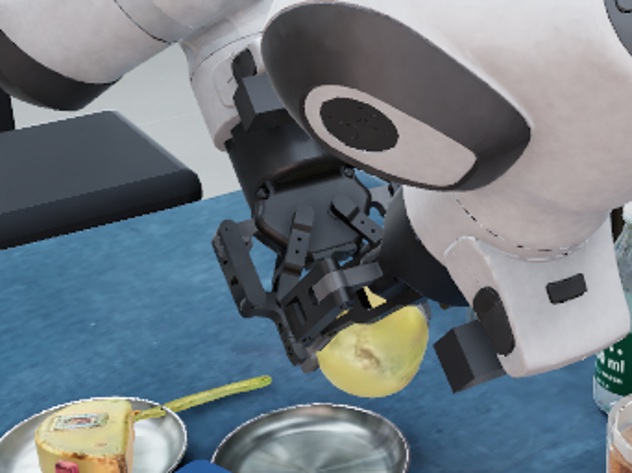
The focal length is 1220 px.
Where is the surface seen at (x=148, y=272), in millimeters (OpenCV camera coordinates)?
(-156, 33, 1165)

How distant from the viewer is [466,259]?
0.547 meters

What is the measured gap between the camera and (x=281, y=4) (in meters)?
0.462

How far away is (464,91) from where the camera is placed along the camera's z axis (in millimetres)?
447

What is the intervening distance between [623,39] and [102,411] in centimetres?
56.9

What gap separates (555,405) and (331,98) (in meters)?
0.521

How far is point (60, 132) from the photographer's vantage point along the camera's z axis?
2081 mm

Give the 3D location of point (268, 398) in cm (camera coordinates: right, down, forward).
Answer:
(-3.6, 12.4, 95.6)

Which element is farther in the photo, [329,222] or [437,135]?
[329,222]

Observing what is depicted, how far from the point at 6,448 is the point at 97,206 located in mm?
942

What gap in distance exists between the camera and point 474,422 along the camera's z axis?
90.6 centimetres

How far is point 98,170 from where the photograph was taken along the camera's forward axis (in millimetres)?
1910

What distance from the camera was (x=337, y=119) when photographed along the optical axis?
18.53 inches

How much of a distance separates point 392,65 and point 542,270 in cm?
14.8

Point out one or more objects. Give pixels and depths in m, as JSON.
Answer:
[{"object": "metal plate", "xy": [311, 446], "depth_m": 0.891}, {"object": "yellow wedge", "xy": [72, 449], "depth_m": 0.852}]

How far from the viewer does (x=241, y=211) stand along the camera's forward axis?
1280 mm

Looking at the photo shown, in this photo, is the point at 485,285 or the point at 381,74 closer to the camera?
the point at 381,74

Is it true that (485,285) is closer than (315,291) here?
Yes
